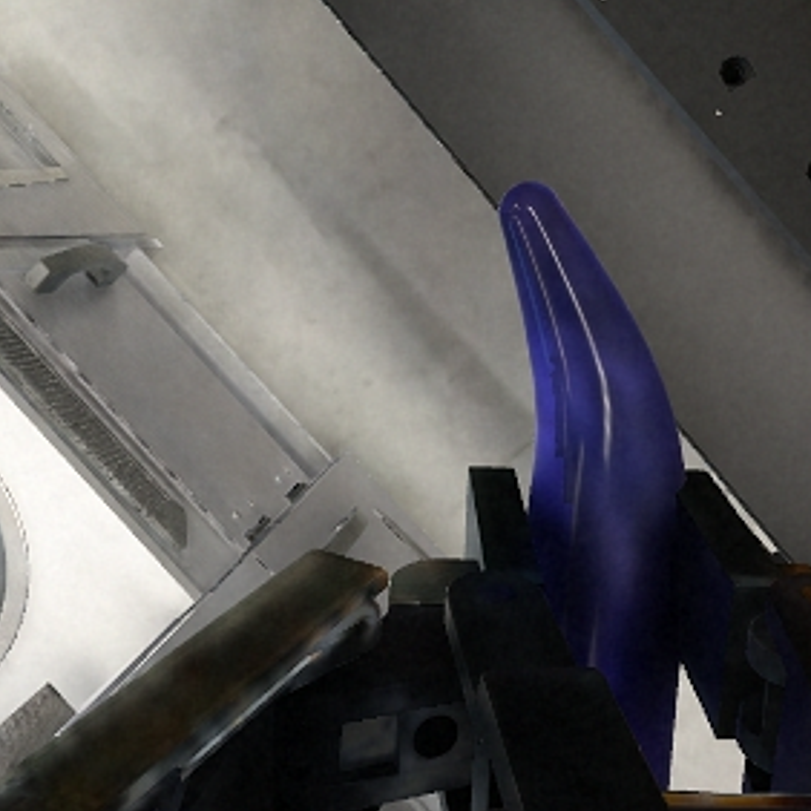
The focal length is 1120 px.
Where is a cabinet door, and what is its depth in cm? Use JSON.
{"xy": [199, 418], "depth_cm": 73.3}
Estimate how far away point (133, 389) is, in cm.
68.3
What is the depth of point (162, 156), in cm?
98.3
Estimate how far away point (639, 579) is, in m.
0.15
